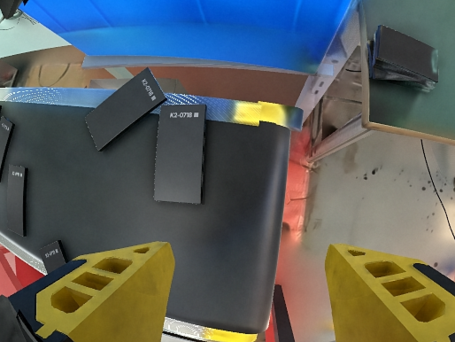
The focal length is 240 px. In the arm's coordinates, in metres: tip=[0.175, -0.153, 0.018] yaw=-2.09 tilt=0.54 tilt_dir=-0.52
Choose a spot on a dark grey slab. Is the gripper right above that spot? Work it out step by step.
Dark grey slab: at (425, 63)
Where the gripper would land: (253, 219)
Offset right in the picture ≈ 0.198 m
Offset up in the picture ≈ 0.160 m
Picture right, in the arm's axes = (cos(yaw), sin(yaw)) = (cos(-2.09), sin(-2.09)) = (-0.496, -0.868)
Picture up, in the arm's axes = (-sin(yaw), cos(yaw)) = (0.868, -0.496)
Move = offset right * picture right + offset up * picture up = 0.198 * (-0.496, -0.868) + 0.160 * (0.868, -0.496) = (0.041, -0.251) m
Goal = tip + move = (0.175, -0.153) + (0.041, -0.251) = (0.216, -0.404) m
Length of the move = sqrt(0.041^2 + (-0.251)^2) = 0.254 m
Lined up (within 0.02 m)? 0.254 >= 0.02, so no
